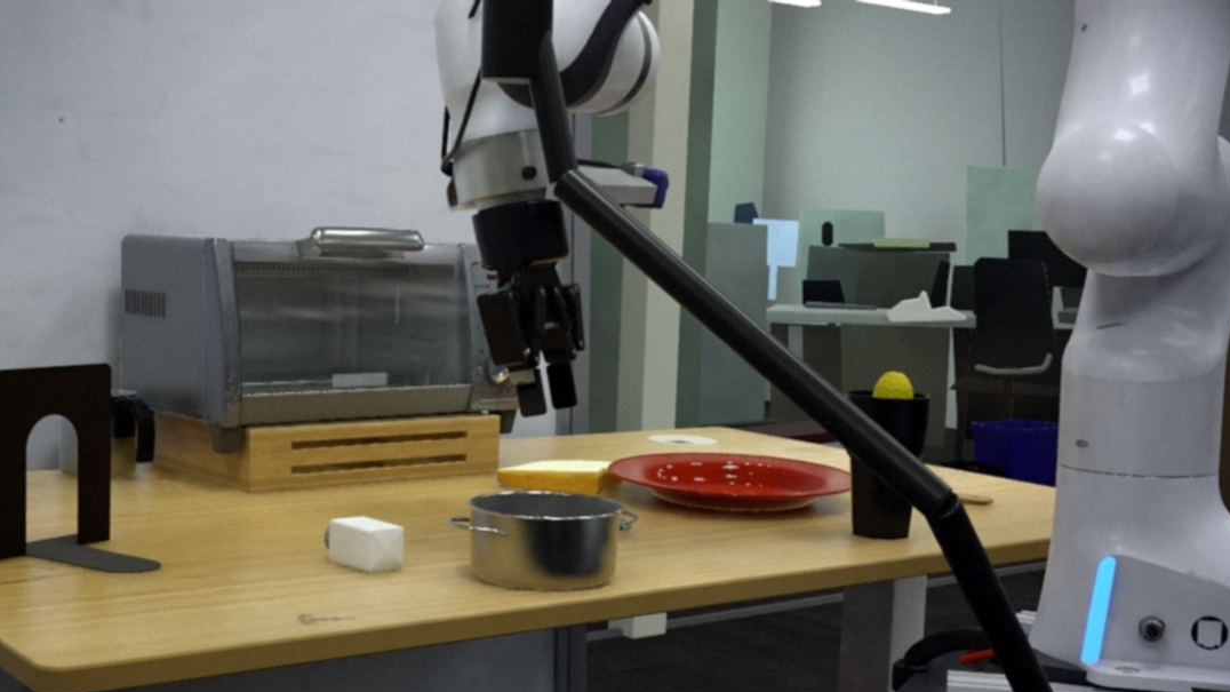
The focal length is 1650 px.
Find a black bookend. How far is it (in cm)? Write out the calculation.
Pixel: (90, 397)
Edge pixels: (62, 562), (81, 364)
Size in the image = sqrt((81 - 62)^2 + (562 - 364)^2) = 199 px
True size ≈ 15.7 cm
Distance = focal length * true size / size in the image = 1650 * 15.7 / 199 = 130.2 cm
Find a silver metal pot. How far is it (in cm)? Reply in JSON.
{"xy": [536, 543], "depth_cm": 122.0}
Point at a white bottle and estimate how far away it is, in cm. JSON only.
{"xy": [345, 545], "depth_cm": 128.5}
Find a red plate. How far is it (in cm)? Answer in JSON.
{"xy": [760, 479], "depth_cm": 176.2}
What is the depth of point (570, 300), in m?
1.398
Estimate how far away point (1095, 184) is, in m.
1.070
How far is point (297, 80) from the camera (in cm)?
190.5
